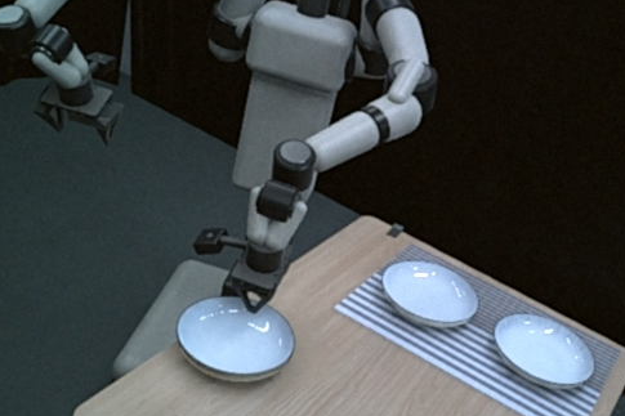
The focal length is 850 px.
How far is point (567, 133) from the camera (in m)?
2.52
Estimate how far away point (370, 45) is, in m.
1.66
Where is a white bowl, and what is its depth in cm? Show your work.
Pixel: (539, 358)
Opposite edges: (495, 327), (592, 375)
Size in pixels = sqrt((592 - 495)^2 + (375 - 327)^2) = 108 px
Physical size ≈ 18.0 cm
Distance from the camera = focal length * physical size / size in pixels = 850 * 18.0 / 108 = 141.7 cm
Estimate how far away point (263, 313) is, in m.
1.37
